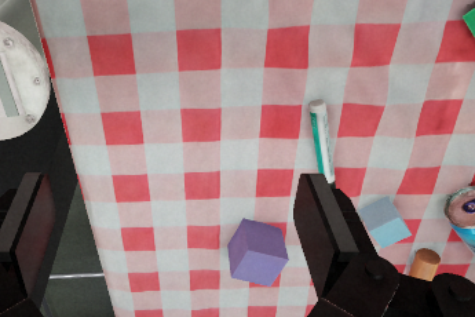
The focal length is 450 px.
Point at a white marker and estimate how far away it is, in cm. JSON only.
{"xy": [324, 168], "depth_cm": 47.5}
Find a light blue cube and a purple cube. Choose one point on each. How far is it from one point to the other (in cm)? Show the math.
Light blue cube: at (390, 232), depth ≈ 49.9 cm
Purple cube: at (251, 247), depth ≈ 50.3 cm
Difference across the image ≈ 15.5 cm
Depth difference = 50.3 - 49.9 = 0.4 cm
Straight-line distance = √(difference across the image² + depth difference²) = √(15.5² + 0.4²) = 15.5 cm
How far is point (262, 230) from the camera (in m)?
0.531
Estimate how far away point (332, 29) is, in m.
0.403
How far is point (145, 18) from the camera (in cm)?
40.1
